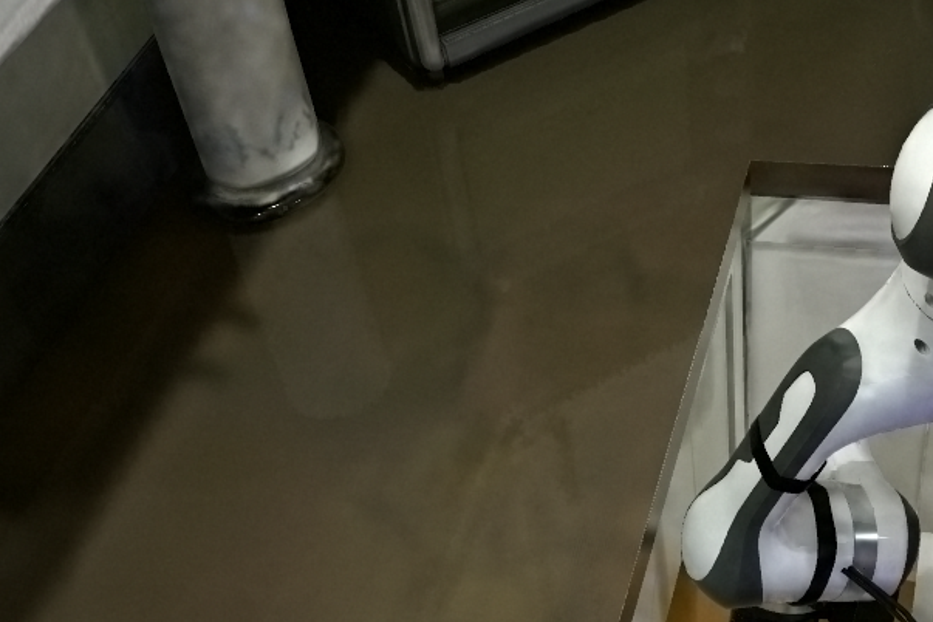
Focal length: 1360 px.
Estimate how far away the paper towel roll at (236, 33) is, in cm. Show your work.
True span ≈ 12.5 cm
Endpoints: (161, 54), (289, 20)
Span in pixels = √((289 − 161)² + (54 − 20)²) = 132 px
Depth = focal length × true span / span in pixels = 1360 × 12.5 / 132 = 128.8 cm
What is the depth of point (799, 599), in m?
1.039
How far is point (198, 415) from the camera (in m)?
1.195
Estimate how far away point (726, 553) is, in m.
0.998
